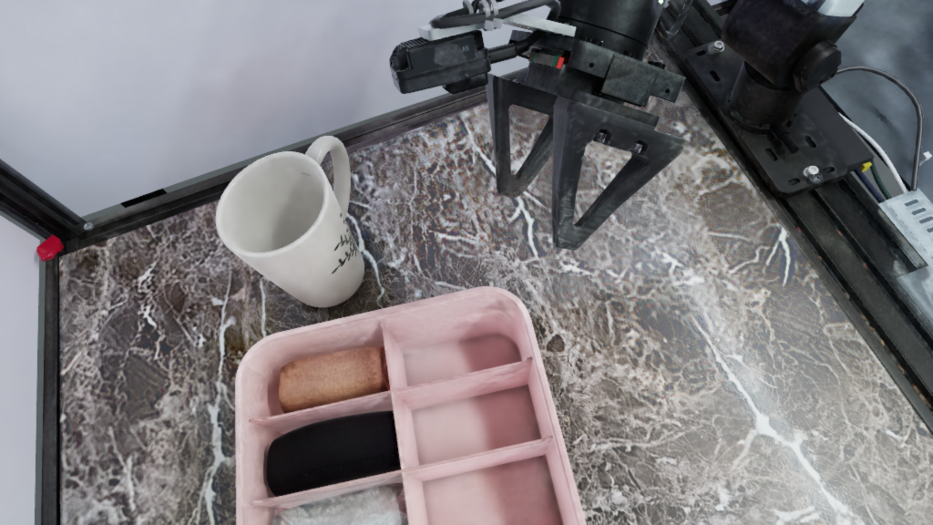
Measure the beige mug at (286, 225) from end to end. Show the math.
Actual span ~ 13.3 cm
Endpoints: (276, 153), (298, 299)
Apparent span = sqrt((298 - 276)**2 + (299 - 153)**2) = 148 px
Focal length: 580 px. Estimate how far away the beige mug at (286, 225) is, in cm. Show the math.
Distance from the camera = focal length * actual span / apparent span = 580 * 13.3 / 148 = 52.1 cm
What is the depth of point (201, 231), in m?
0.627
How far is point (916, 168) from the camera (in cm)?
54.0
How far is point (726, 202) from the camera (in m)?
0.564
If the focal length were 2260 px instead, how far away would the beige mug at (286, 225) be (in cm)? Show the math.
Distance from the camera = focal length * actual span / apparent span = 2260 * 13.3 / 148 = 203.1 cm
